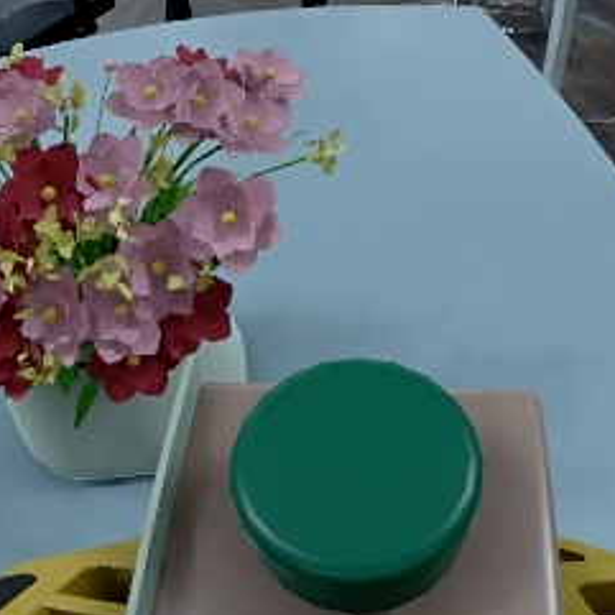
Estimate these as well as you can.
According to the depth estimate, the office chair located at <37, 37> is 1.620 metres from the camera.
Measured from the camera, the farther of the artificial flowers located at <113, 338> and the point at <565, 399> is the point at <565, 399>.
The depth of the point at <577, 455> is 0.259 metres.
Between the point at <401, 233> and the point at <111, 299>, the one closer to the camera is the point at <111, 299>.
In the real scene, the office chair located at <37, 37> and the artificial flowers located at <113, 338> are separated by 1.900 metres, point to point.
